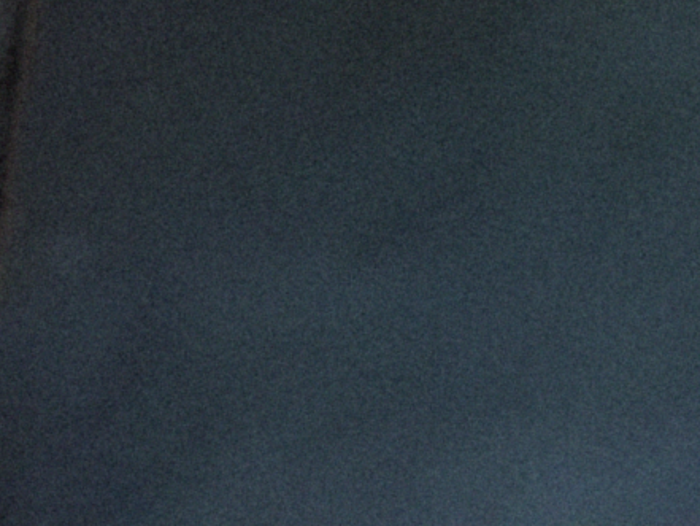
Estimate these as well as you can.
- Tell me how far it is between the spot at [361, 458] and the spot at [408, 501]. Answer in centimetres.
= 1.2
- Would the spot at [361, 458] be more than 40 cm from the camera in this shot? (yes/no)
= no
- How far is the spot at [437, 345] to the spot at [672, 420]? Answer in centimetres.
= 4.0
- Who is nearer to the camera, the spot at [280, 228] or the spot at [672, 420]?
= spot at [672, 420]
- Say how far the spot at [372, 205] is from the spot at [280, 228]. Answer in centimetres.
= 2.0
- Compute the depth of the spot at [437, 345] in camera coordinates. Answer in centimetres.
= 18.6
